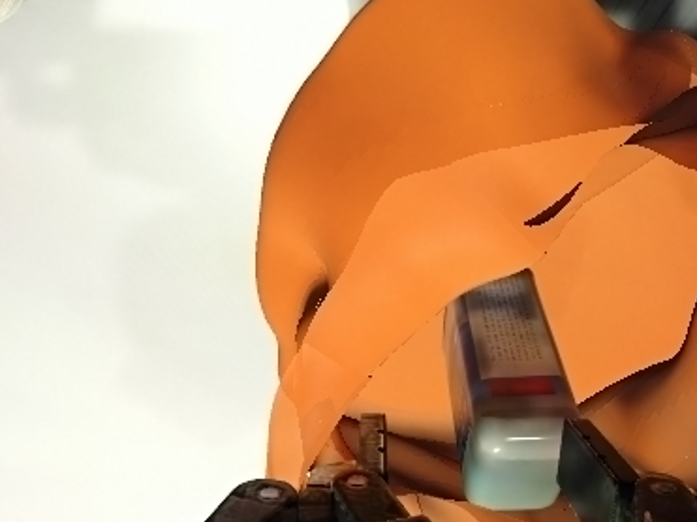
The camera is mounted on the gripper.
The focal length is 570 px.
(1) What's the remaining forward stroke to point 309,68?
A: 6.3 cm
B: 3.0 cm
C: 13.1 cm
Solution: A
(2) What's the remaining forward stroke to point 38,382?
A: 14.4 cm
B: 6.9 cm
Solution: A
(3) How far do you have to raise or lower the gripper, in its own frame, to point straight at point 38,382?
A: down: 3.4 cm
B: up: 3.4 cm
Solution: A
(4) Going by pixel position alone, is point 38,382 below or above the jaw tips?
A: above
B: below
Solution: A
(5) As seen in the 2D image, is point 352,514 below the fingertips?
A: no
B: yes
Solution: B
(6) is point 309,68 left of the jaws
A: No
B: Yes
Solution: B
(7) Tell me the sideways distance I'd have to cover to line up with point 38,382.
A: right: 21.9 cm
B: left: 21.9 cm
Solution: B
